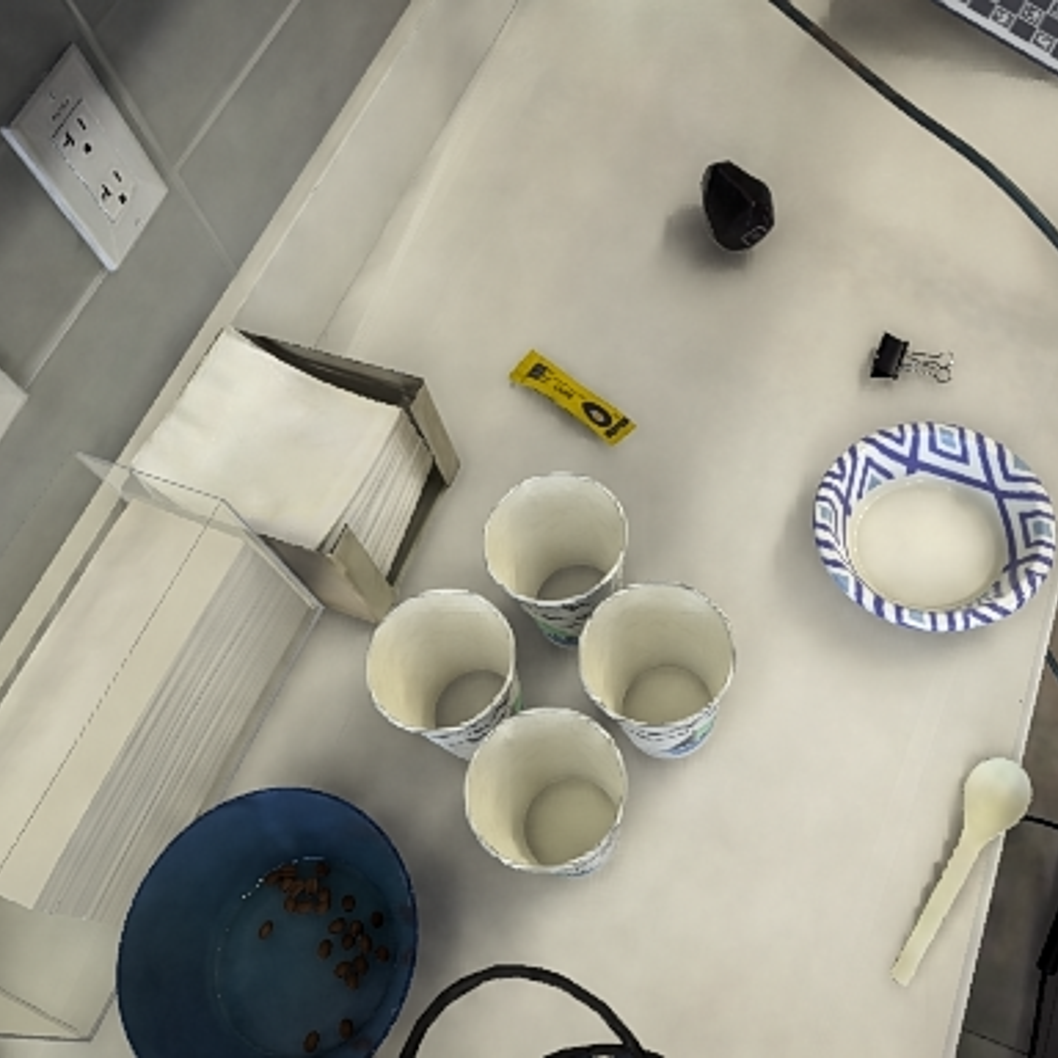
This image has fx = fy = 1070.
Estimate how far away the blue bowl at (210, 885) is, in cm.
62.6
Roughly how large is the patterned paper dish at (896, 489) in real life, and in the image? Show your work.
Physical size ≈ 15.0 cm
Edges: (813, 526), (1055, 526)
Size in pixels = 1055 - 813 = 242 px
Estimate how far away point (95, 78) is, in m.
0.61
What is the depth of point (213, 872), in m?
0.66
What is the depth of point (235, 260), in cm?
78.3
